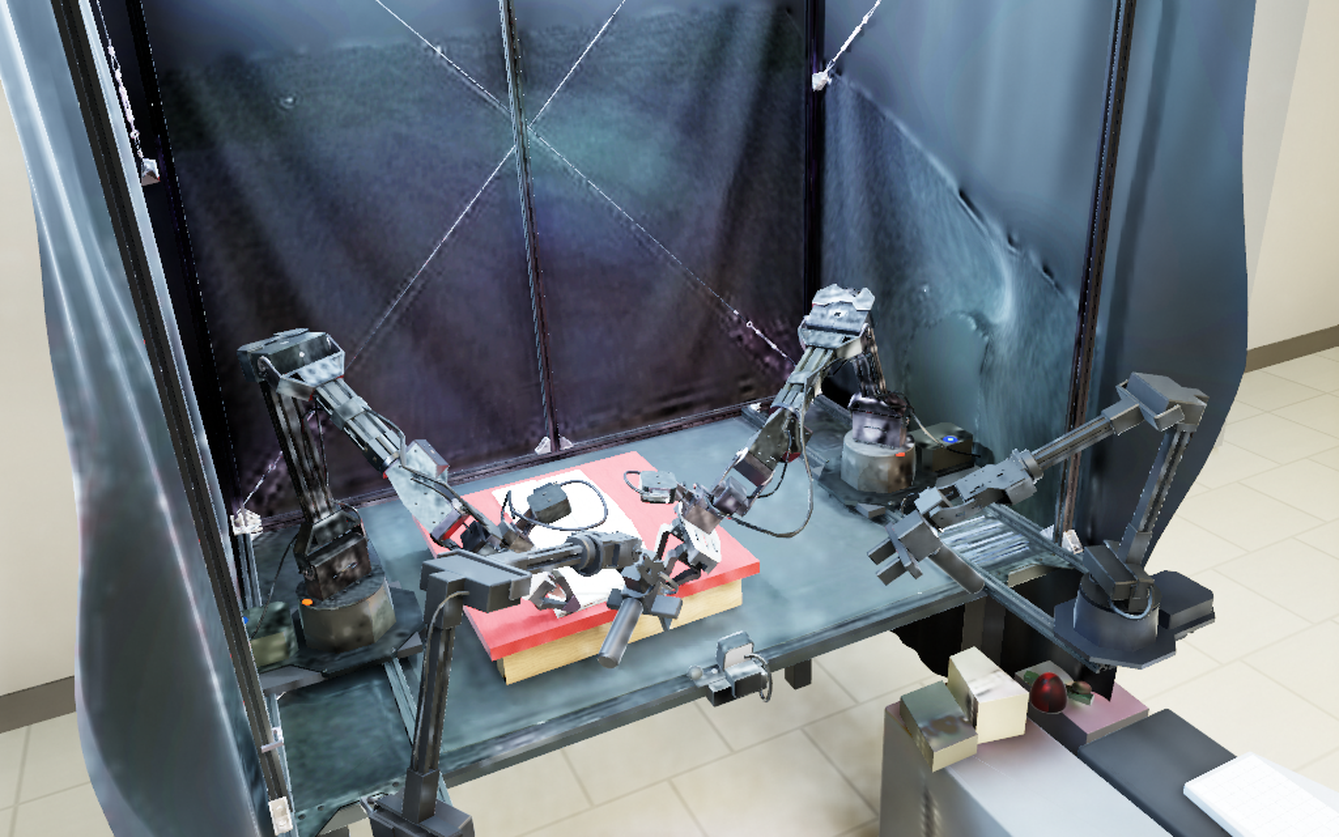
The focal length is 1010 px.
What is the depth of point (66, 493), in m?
2.37
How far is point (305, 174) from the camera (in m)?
1.65
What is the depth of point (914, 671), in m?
2.54
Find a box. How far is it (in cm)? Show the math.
Location: (930, 709)
Edges: (918, 689), (959, 761)
Size in pixels = √((959 − 918)² + (761 − 689)²) = 83 px
True size ≈ 13.4 cm
Distance = focal length × true size ÷ size in pixels = 1010 × 13.4 ÷ 83 = 163.1 cm
